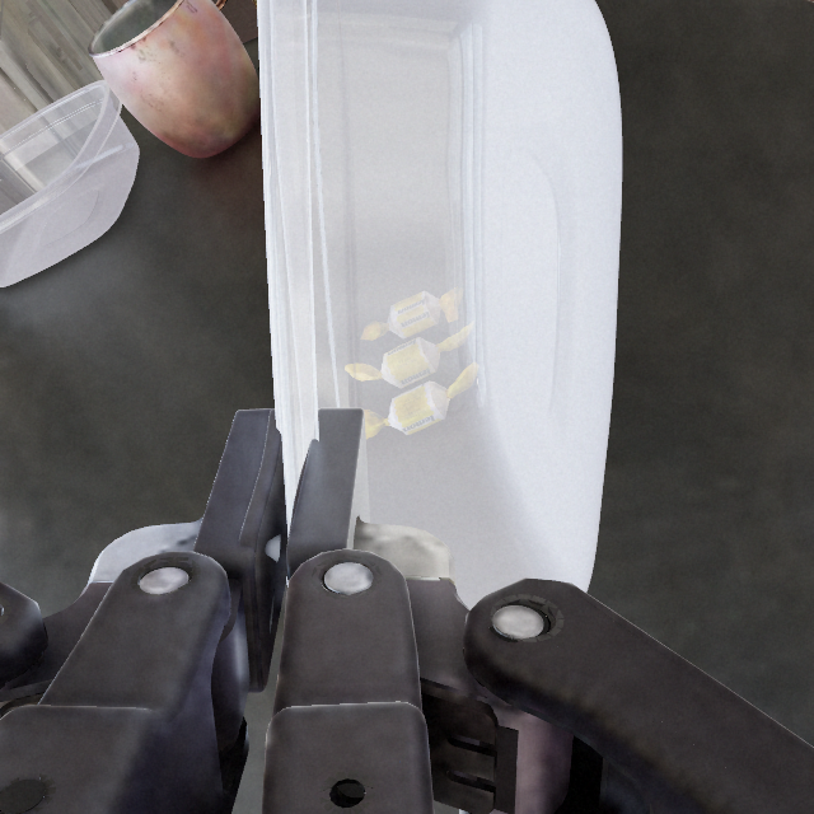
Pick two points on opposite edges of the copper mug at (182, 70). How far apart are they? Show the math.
Real size: about 9.0 cm
Edge pixels: (124, 106), (238, 38)
Size in pixels = sqrt((238 - 124)^2 + (106 - 38)^2) = 133 px
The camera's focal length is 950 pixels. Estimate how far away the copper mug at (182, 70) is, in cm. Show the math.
Distance = focal length * real size / size in pixels = 950 * 9.0 / 133 = 64.3 cm
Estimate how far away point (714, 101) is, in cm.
42.9
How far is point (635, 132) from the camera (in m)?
0.443
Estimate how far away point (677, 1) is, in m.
0.499
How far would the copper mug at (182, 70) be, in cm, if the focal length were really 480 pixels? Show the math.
Distance = focal length * real size / size in pixels = 480 * 9.0 / 133 = 32.5 cm
